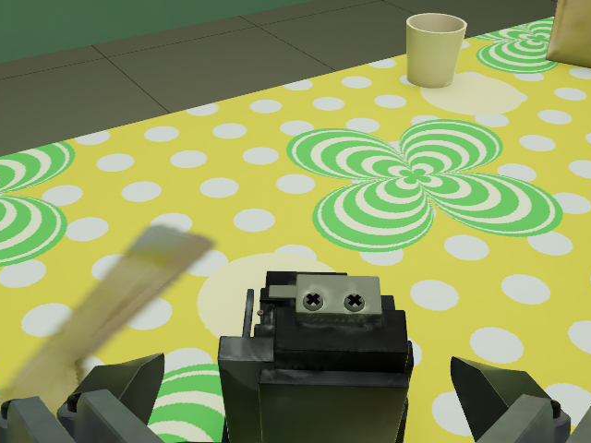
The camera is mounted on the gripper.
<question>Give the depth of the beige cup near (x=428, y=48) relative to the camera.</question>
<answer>60.7 cm</answer>
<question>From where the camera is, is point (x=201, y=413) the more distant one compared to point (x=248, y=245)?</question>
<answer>No</answer>
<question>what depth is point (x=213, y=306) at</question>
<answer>39.1 cm</answer>
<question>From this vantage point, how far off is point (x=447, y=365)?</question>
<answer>35.8 cm</answer>
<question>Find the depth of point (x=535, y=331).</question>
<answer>37.8 cm</answer>
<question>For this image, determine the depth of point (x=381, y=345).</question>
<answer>20.4 cm</answer>
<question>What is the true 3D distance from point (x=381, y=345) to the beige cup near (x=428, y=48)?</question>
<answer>44.8 cm</answer>
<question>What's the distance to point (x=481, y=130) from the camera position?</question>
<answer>56.6 cm</answer>
